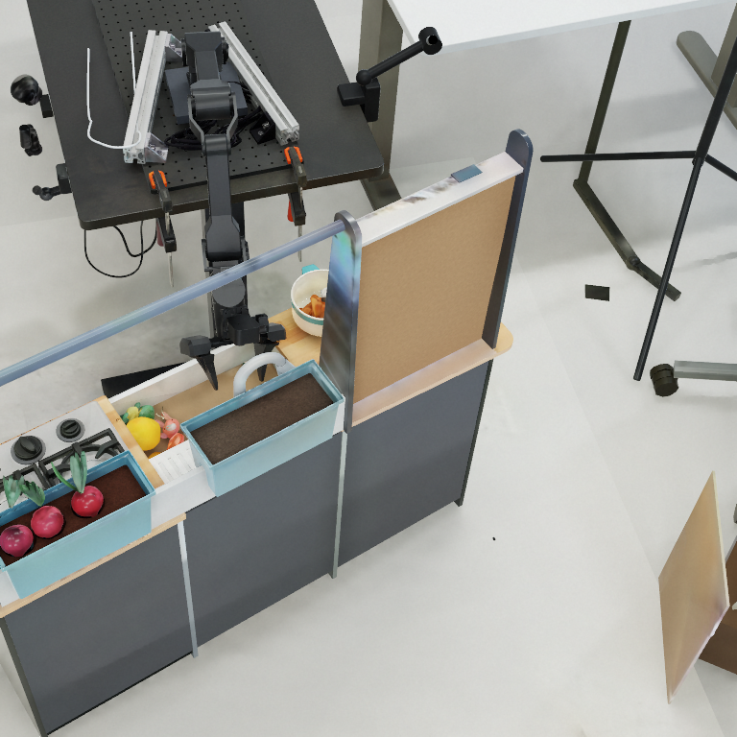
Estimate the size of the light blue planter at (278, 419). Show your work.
True size ≈ 26.7 cm
Endpoints: (194, 462), (338, 390)
Size in pixels = √((338 − 194)² + (462 − 390)²) = 161 px
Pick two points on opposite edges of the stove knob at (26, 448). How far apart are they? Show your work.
True size ≈ 4.8 cm
Endpoints: (13, 448), (41, 448)
Size in pixels = 41 − 13 = 28 px
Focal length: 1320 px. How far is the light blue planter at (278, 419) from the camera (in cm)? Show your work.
Distance = focal length × true size ÷ size in pixels = 1320 × 26.7 ÷ 161 = 218.9 cm
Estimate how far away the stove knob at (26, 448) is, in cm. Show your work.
Distance = focal length × true size ÷ size in pixels = 1320 × 4.8 ÷ 28 = 226.3 cm
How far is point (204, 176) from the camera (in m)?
2.516
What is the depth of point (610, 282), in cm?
336.9
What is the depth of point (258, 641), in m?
2.723
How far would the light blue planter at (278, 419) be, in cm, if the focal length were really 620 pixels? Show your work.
Distance = focal length × true size ÷ size in pixels = 620 × 26.7 ÷ 161 = 102.8 cm
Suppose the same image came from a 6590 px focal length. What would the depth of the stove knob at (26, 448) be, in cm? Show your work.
Distance = focal length × true size ÷ size in pixels = 6590 × 4.8 ÷ 28 = 1129.7 cm
